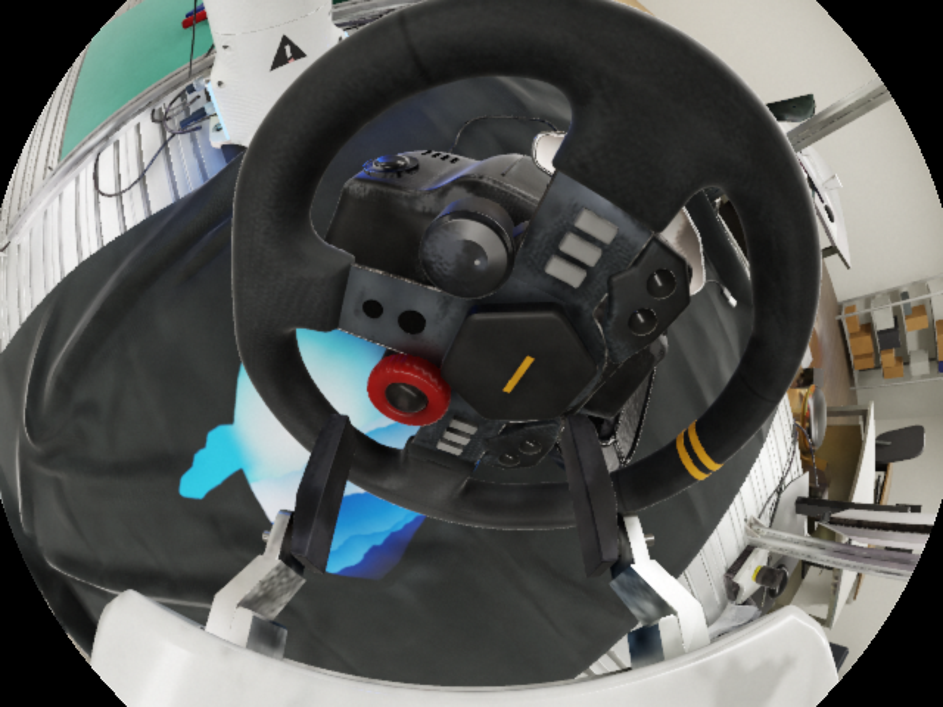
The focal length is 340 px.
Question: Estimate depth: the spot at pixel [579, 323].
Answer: approximately 0.129 m

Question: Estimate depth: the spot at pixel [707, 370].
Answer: approximately 0.389 m

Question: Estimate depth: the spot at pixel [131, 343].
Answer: approximately 0.213 m

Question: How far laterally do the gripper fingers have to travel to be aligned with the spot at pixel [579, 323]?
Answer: right: 0.048 m

